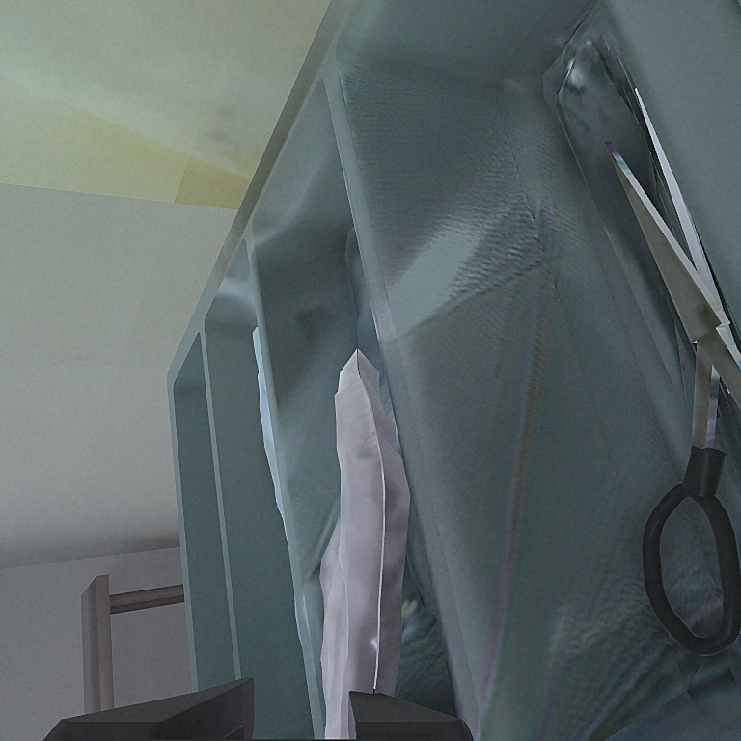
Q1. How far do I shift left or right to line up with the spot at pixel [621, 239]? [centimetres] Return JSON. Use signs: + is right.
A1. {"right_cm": 10.2}

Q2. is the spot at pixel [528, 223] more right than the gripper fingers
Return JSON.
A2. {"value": true}

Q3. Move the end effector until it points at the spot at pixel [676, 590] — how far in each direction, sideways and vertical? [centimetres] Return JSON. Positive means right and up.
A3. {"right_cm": 11.5, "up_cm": 2.1}

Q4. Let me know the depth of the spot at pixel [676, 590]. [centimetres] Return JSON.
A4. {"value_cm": 20.6}

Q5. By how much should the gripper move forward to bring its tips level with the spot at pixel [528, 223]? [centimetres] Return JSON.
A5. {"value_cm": 7.7}

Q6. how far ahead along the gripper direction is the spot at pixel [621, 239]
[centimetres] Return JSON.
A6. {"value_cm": 4.1}

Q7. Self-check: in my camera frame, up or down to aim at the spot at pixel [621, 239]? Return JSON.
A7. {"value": "up"}

